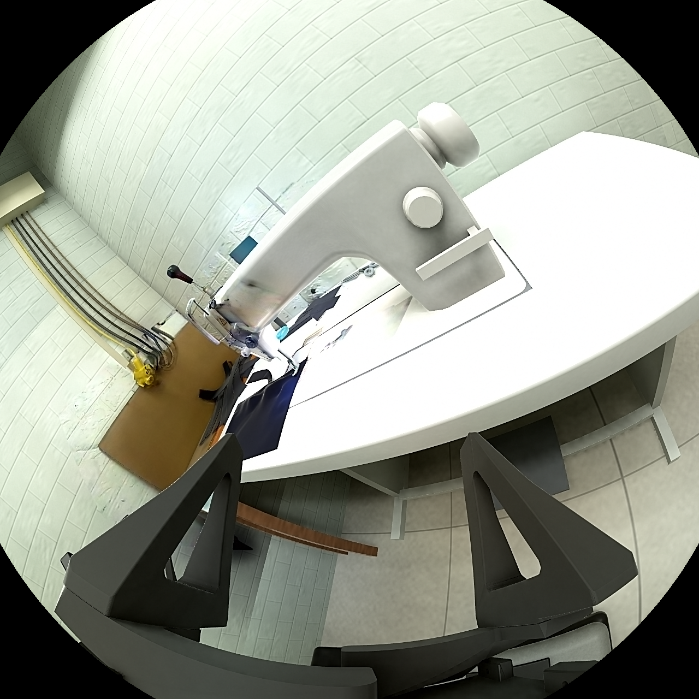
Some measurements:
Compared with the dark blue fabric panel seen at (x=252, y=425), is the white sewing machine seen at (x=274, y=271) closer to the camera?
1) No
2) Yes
2) Yes
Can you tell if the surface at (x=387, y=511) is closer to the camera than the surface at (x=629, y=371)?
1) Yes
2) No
2) No
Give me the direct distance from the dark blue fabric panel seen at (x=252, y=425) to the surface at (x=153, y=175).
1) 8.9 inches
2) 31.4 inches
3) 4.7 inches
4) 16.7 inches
2) 31.4 inches
